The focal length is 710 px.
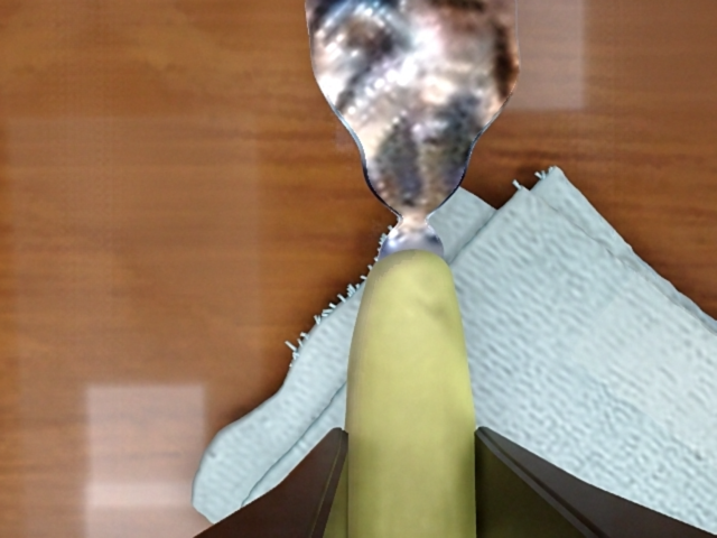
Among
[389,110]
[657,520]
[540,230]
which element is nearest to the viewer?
[657,520]

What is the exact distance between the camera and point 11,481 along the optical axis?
161 mm

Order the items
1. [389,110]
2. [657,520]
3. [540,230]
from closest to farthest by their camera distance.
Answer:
1. [657,520]
2. [389,110]
3. [540,230]

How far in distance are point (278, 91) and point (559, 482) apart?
10.7 cm

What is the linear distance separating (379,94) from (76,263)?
0.089 metres

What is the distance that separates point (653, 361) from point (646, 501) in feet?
0.099

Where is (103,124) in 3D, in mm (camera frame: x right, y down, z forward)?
(-56, -32, 156)

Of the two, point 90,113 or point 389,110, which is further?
point 90,113

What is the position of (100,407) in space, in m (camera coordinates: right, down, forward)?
(-0.059, 0.031, 0.160)

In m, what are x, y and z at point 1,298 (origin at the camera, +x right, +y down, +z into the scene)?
(-0.080, 0.007, 0.158)

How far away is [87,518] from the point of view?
162 mm

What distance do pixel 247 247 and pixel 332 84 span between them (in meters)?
0.061

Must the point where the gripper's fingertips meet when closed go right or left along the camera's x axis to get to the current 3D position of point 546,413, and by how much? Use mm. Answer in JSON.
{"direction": "right", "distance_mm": 32}

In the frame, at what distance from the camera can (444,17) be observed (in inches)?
4.13

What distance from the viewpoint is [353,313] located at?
0.152 meters

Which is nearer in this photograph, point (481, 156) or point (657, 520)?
point (657, 520)

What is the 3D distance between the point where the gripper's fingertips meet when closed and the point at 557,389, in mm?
47

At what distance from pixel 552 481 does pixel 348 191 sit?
92mm

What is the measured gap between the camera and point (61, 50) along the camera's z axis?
0.155 m

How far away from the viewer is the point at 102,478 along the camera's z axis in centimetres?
16.1

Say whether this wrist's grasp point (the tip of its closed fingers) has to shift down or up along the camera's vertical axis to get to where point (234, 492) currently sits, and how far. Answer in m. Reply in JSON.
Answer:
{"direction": "down", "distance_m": 0.019}

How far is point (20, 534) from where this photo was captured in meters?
0.162

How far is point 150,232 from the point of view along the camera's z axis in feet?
0.516

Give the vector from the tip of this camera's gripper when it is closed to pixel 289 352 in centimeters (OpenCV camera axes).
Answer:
(-2.3, -1.1, 4.2)

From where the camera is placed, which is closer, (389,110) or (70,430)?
(389,110)

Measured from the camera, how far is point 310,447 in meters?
0.151

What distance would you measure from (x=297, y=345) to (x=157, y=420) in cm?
3.6
